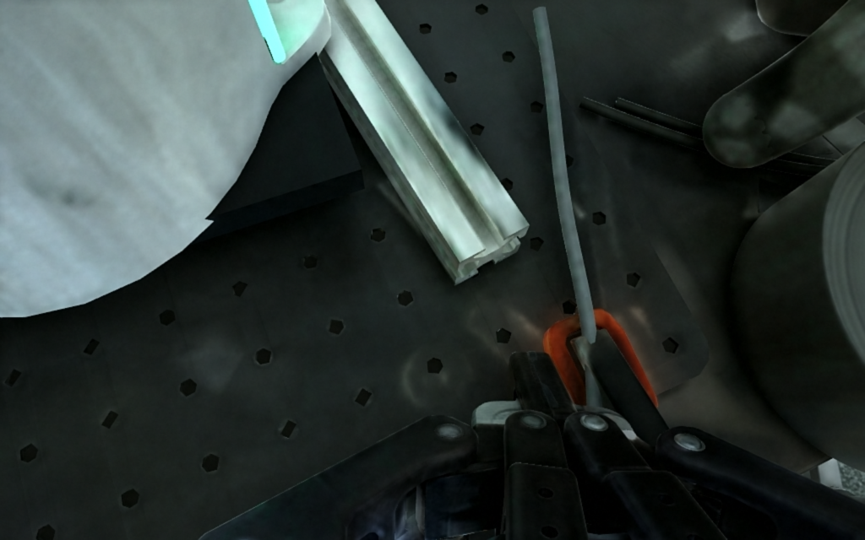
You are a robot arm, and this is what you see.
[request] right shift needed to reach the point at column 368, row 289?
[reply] nope
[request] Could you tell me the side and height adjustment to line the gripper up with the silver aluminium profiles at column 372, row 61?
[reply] 50mm left; 94mm up
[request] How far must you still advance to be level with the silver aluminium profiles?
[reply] about 64mm
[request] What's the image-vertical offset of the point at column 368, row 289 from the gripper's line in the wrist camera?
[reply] 17mm up
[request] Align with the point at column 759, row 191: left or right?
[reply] right
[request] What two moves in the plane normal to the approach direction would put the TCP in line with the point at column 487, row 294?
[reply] 9mm left; 16mm up
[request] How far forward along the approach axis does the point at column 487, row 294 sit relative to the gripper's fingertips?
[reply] about 35mm
